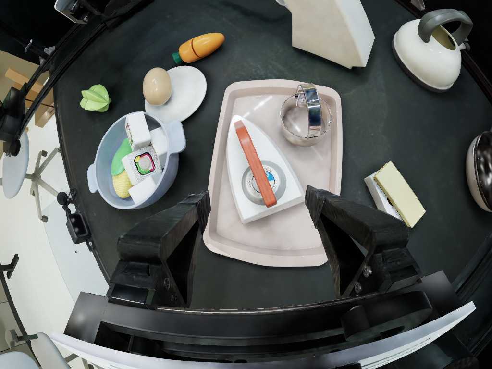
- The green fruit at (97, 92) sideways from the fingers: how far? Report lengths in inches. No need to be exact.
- Something like 10 in to the left.
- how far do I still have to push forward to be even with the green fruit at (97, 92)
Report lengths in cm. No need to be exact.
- 21 cm from the fingertips.
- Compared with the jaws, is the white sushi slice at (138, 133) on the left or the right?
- For the white sushi slice at (138, 133), it's left.
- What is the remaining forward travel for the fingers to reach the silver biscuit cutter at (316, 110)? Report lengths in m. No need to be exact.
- Approximately 0.07 m.
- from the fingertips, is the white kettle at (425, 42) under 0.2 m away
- no
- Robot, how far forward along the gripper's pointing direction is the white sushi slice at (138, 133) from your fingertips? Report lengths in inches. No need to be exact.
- About 4 in.
